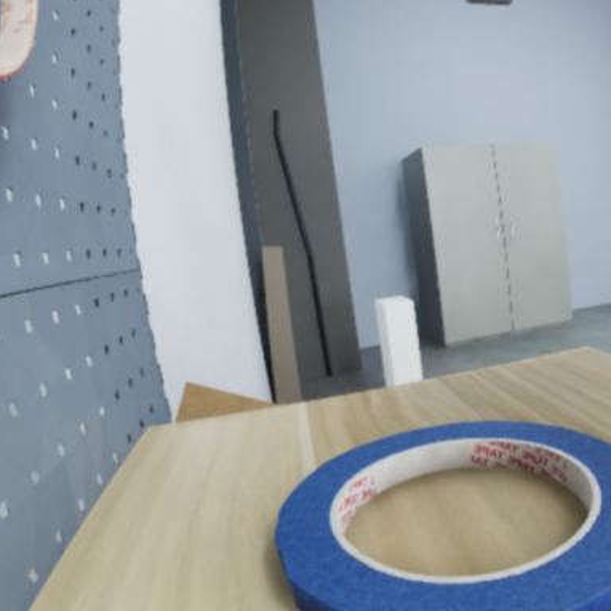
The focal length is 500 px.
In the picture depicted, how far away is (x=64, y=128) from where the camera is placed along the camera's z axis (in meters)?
0.221

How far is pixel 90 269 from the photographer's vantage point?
0.243 m

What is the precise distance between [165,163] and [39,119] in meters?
0.993

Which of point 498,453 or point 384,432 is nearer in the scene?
point 498,453

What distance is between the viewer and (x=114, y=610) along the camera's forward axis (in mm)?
121

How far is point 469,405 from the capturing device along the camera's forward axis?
0.780ft

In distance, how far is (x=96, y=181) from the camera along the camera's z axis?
0.264 metres

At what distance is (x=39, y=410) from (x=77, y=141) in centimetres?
14.5

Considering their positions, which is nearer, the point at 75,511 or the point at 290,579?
the point at 290,579

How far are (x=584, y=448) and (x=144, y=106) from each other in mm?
1079

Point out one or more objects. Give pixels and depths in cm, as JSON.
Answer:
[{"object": "blue tape roll", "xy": [378, 603], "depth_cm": 9.7}]

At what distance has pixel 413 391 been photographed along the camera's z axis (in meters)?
0.277

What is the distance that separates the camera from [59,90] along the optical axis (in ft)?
0.704

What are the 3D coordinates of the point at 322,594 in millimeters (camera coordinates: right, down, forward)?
(2, 68, 104)

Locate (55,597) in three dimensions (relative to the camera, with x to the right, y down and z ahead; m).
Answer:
(-0.085, 0.091, 0.127)

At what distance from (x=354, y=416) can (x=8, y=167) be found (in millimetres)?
201

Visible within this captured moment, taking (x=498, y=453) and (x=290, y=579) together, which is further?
(x=498, y=453)

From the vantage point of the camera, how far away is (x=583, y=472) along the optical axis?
130mm
